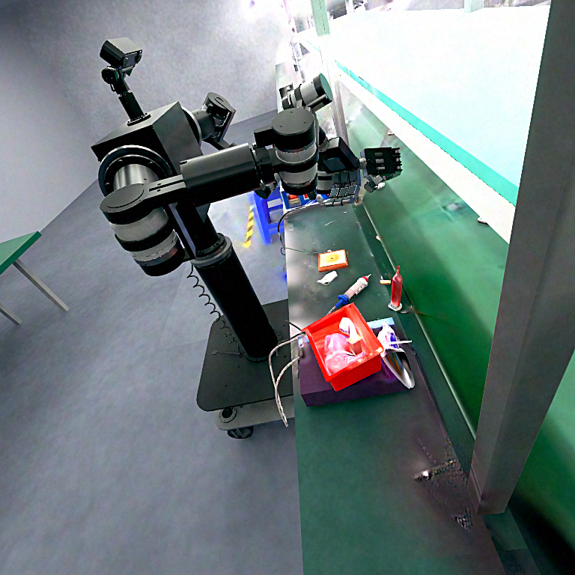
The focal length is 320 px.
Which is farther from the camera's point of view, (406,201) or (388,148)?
(406,201)

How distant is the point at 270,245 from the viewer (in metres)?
2.911

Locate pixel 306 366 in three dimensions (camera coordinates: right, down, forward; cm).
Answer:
(4.8, 19.7, 80.9)

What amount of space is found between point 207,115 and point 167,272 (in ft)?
2.644

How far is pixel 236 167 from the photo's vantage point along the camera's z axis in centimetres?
55.1

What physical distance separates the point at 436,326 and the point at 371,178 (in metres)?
0.629

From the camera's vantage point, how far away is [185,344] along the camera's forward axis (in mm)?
2272

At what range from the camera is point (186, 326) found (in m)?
2.409

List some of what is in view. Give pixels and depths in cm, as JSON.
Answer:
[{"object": "glue dispenser syringe", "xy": [351, 294], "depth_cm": 101.7}, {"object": "square orange-bordered slab", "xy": [335, 257], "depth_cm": 118.4}, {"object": "red capped dispenser", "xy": [393, 306], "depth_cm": 94.2}, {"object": "red plastic crate", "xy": [317, 329], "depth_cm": 87.7}]

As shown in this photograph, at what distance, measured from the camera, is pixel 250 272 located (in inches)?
105.83

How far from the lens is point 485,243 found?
1.048 m

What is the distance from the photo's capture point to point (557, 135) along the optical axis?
0.568ft

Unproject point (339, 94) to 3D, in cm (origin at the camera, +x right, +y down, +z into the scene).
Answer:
(19.5, -72.3, 121.4)

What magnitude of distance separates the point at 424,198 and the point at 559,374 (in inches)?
47.15

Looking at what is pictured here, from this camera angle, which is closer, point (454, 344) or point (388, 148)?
point (454, 344)

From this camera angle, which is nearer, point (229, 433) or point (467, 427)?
point (467, 427)

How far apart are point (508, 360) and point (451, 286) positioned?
0.723 m

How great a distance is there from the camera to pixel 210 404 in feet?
4.443
